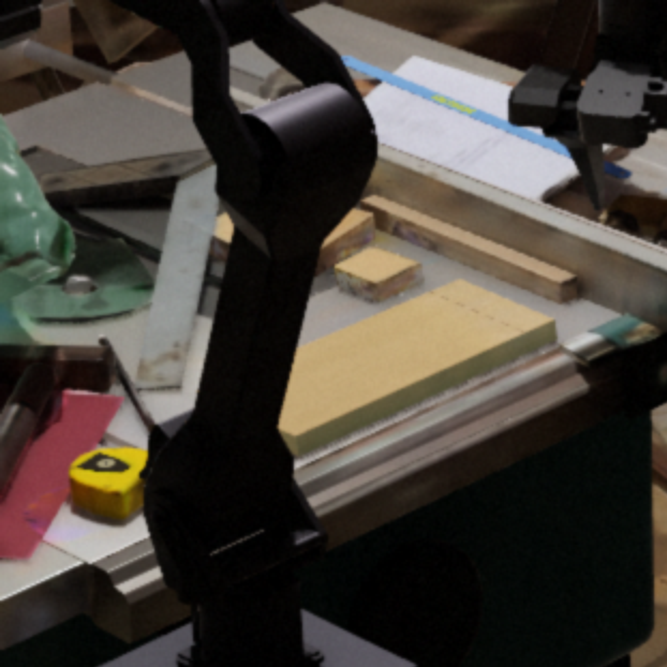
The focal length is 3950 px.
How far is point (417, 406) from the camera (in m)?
2.658
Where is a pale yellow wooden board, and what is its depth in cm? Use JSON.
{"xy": [324, 380], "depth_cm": 265.5}
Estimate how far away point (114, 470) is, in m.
2.529
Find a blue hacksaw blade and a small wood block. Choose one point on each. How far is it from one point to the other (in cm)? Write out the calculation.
Blue hacksaw blade: at (526, 131), depth ≈ 303.2 cm
Small wood block: at (367, 273), depth ≈ 280.8 cm
Gap in the image plane ≈ 16.1 cm
Depth gap = 303.2 − 280.8 = 22.4 cm
Straight-line distance = √(gap in the image plane² + depth gap²) = √(16.1² + 22.4²) = 27.6 cm
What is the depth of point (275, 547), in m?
2.303
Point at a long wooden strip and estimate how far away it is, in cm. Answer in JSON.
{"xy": [382, 209], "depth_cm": 290.4}
